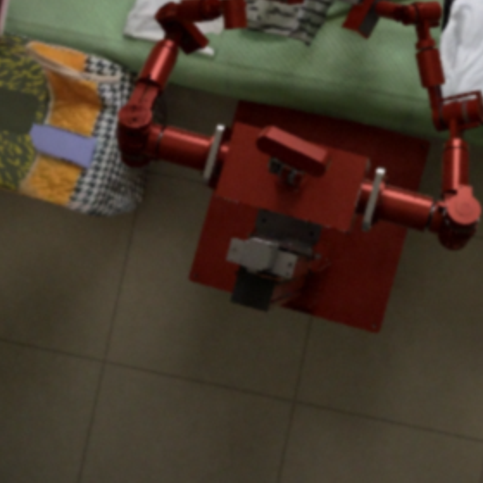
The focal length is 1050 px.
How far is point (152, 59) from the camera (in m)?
2.44
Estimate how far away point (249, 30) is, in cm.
282.3
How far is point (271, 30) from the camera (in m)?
2.82
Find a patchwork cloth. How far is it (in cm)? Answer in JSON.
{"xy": [25, 109], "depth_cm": 283.3}
